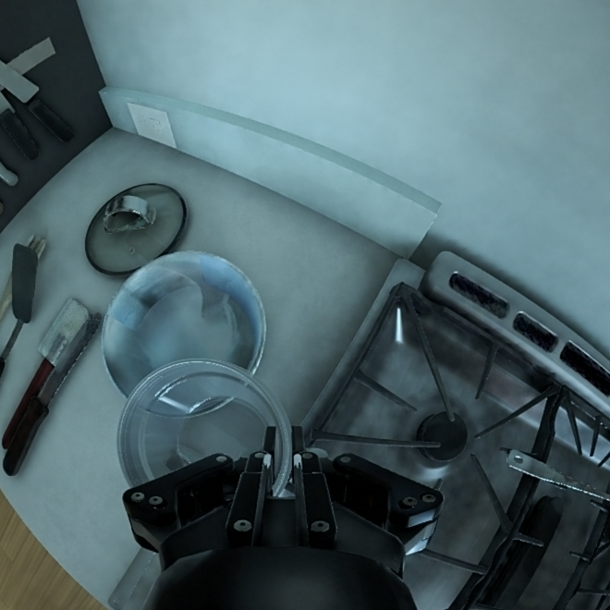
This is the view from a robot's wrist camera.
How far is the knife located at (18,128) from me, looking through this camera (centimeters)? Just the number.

30.5

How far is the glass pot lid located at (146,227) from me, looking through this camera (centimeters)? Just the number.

38.3

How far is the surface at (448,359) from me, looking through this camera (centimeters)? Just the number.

37.3

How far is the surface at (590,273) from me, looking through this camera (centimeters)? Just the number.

25.5

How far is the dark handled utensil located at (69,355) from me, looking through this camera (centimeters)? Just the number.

31.6

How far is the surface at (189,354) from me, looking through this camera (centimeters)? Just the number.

33.5

